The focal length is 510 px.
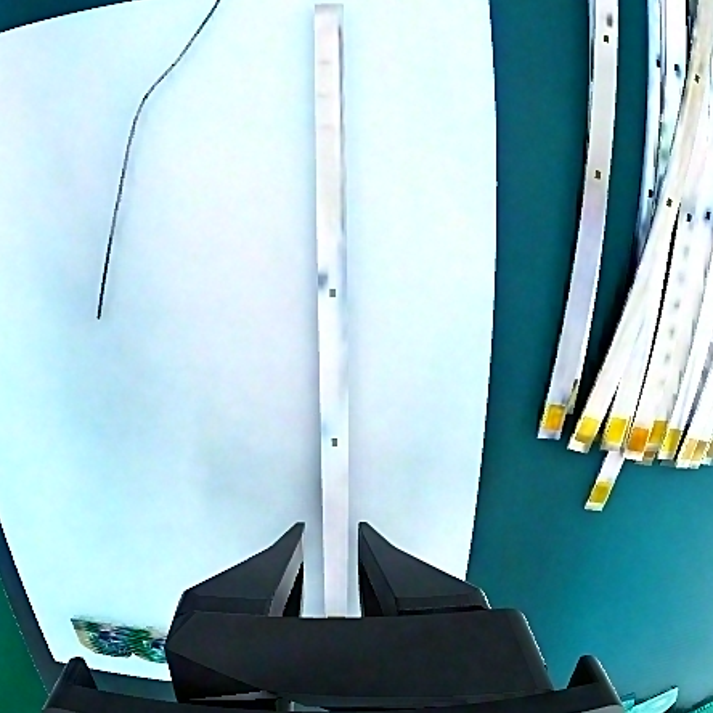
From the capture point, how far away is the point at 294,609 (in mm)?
142

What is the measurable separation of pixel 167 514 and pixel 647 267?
195mm

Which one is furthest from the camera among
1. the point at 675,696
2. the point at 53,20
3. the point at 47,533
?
the point at 675,696

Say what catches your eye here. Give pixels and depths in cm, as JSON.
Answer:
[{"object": "white sheet", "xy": [215, 360], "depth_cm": 16.3}]

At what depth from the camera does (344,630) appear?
0.085m

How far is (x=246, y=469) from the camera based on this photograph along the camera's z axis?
17.4cm

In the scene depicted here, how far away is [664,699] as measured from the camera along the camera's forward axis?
9.01 inches

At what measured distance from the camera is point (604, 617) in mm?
206

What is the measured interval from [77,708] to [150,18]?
0.185 metres

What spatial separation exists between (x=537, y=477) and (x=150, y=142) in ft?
0.593

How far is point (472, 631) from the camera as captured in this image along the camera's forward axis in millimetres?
84

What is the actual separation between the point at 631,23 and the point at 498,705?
0.206 meters

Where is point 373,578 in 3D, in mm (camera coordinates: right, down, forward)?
(5, 58, 124)

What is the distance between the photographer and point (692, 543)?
198 millimetres

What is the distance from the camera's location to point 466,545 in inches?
7.32

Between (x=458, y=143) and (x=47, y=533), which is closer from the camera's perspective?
(x=458, y=143)

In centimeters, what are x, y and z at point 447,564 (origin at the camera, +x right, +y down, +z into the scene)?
(3.7, 8.2, 18.8)

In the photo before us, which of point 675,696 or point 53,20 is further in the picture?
point 675,696
